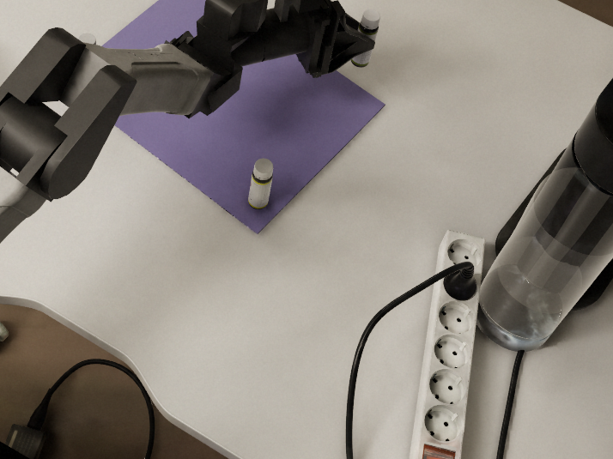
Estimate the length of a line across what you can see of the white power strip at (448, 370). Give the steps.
Physical span ≈ 5.3 cm
Edge pixels: (422, 367), (470, 374)
Apparent span = √((470 - 422)² + (374 - 367)²) = 49 px
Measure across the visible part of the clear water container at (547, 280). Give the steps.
Physical span ≈ 9.2 cm
Edge pixels: (501, 250), (577, 300)
Apparent span = √((577 - 501)² + (300 - 250)²) = 91 px
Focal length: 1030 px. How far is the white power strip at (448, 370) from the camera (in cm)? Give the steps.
Depth = focal length · physical span / apparent span = 1030 · 5.3 / 49 = 111.4 cm
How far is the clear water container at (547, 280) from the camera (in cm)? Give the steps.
Depth = focal length · physical span / apparent span = 1030 · 9.2 / 91 = 104.1 cm
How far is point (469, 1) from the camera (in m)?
1.454
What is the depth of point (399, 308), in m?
1.174
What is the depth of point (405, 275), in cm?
119.8
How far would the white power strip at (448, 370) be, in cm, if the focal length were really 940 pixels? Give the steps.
Depth = focal length · physical span / apparent span = 940 · 5.3 / 49 = 101.7 cm
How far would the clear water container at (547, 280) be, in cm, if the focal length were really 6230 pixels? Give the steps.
Depth = focal length · physical span / apparent span = 6230 · 9.2 / 91 = 629.8 cm
